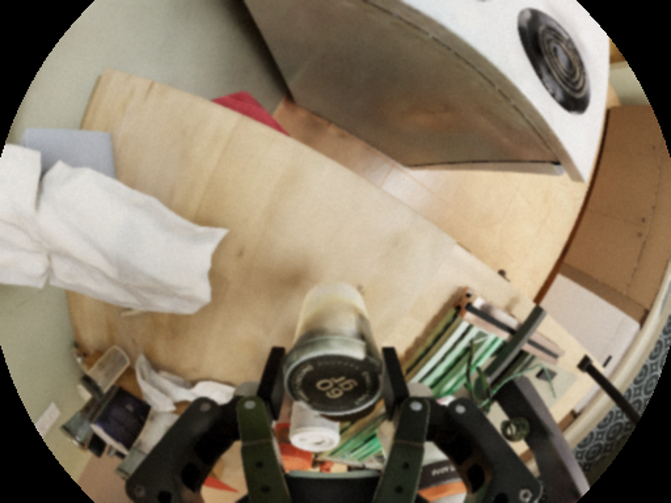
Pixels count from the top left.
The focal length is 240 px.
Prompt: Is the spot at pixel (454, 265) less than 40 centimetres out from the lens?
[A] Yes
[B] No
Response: [A] Yes

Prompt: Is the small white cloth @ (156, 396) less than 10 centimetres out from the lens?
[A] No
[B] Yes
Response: [A] No

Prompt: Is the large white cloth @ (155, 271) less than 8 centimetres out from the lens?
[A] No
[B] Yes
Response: [A] No

